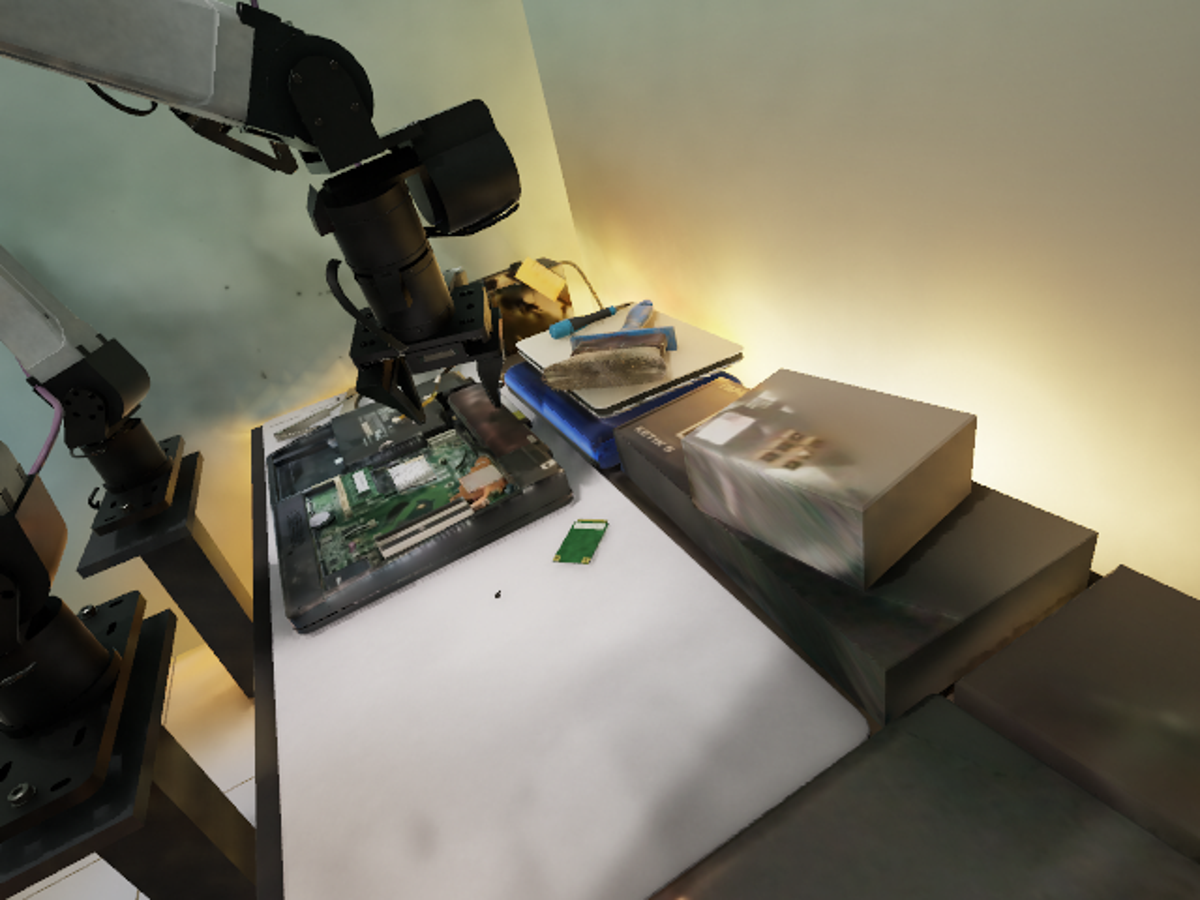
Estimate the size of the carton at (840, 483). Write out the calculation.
True span: about 15.9 cm
Endpoints: (682, 446), (950, 510)
Span in the image = sqrt((950 - 682)^2 + (510 - 446)^2) = 276 px
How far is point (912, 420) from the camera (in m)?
0.367
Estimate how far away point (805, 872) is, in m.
0.267
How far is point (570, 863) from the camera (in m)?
0.294
